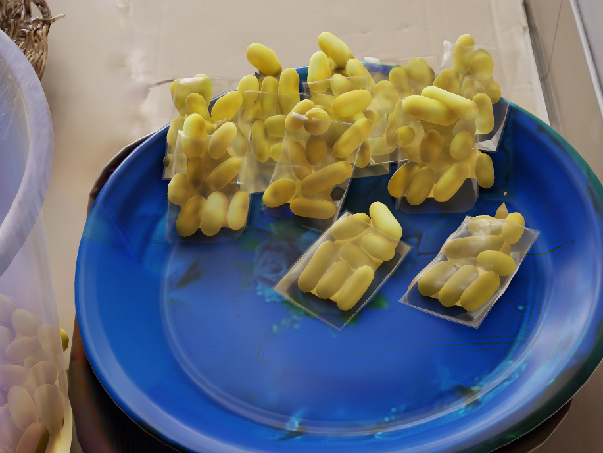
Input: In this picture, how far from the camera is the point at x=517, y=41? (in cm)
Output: 99.6
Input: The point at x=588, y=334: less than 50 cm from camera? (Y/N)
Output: N
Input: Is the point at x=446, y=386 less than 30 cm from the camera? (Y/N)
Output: N
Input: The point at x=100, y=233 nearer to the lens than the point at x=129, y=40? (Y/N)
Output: Y
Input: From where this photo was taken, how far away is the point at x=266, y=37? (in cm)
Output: 100.9
